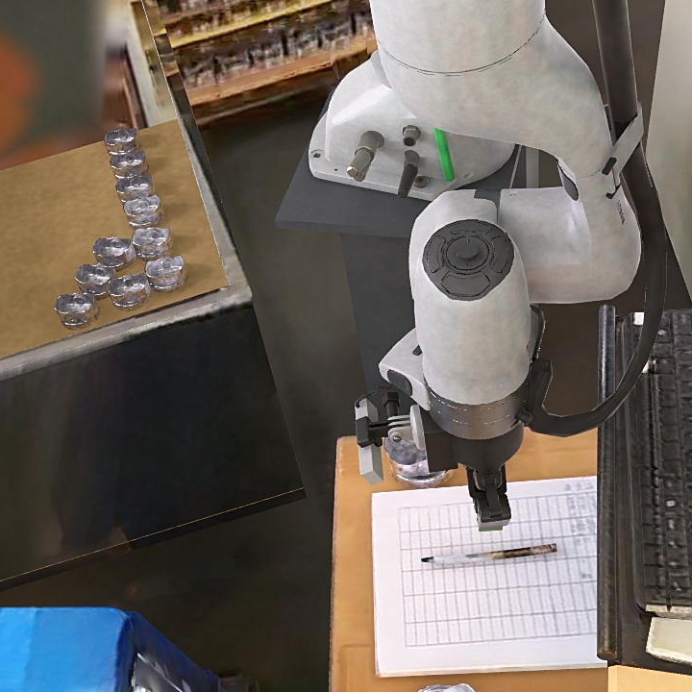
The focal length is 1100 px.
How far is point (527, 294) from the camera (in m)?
0.837
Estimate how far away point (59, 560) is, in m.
1.746
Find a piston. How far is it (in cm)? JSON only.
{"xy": [174, 278], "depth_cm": 211.9}
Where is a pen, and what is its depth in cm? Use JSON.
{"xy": [480, 556], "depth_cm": 112.7}
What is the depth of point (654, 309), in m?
0.946
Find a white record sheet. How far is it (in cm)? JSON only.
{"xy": [508, 670], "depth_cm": 105.6}
